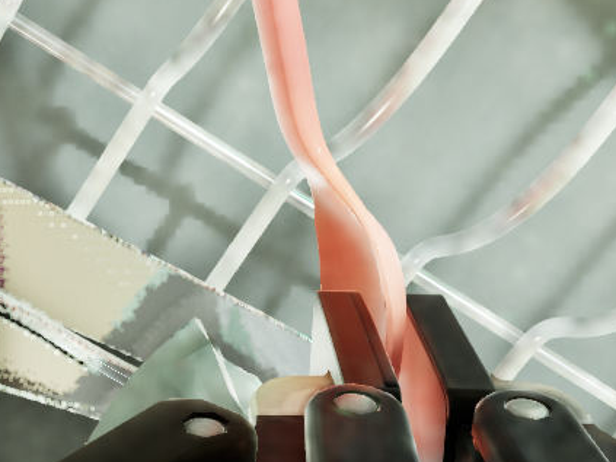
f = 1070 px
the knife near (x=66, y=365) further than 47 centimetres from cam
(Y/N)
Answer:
N.
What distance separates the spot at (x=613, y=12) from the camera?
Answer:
~24.1 centimetres.
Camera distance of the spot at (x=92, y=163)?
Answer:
~23.6 centimetres.
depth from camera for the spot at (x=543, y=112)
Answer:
~24.6 centimetres.
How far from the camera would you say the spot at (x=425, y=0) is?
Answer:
~23.6 centimetres.
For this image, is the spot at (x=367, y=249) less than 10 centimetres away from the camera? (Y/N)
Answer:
N.
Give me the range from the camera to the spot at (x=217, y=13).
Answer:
~16.9 centimetres.
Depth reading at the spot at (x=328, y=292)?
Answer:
~16.7 centimetres.
